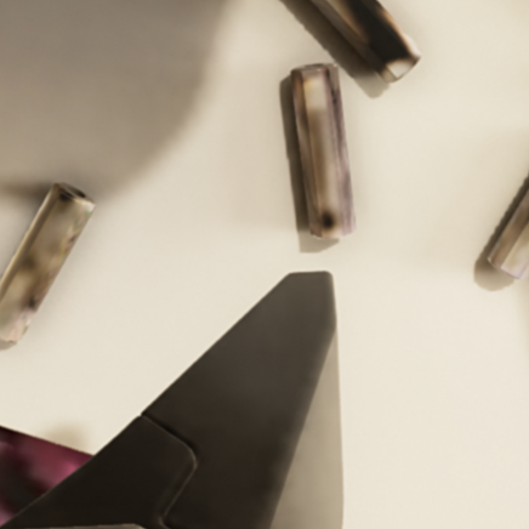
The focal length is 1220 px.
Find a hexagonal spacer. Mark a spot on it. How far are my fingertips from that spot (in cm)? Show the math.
Where the fingertips would meet: pixel (436, 321), depth ≈ 11.2 cm
Hexagonal spacer: pixel (324, 81), depth ≈ 16.0 cm
Ahead = object depth - fingertip depth = 16.0 - 11.2 = 4.8 cm
Right of the fingertips ≈ -1.1 cm
Down from the fingertips ≈ -3.0 cm
Straight-line distance = √(ahead² + right² + down²) = √(4.8² + (-1.1)² + (-3.0)²) = 5.8 cm
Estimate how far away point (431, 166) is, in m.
0.169
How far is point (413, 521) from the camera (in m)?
0.185
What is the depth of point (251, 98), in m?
0.166
